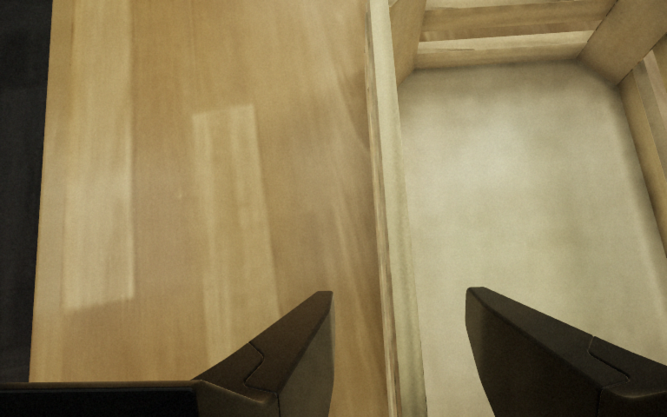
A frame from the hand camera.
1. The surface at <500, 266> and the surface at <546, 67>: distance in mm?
Approximately 91mm
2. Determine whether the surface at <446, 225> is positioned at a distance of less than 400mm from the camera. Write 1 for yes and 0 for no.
1
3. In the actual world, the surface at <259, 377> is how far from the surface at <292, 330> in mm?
Approximately 19mm
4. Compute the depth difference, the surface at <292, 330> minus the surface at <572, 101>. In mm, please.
Approximately -106mm
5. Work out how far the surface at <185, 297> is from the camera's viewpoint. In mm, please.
Approximately 174mm
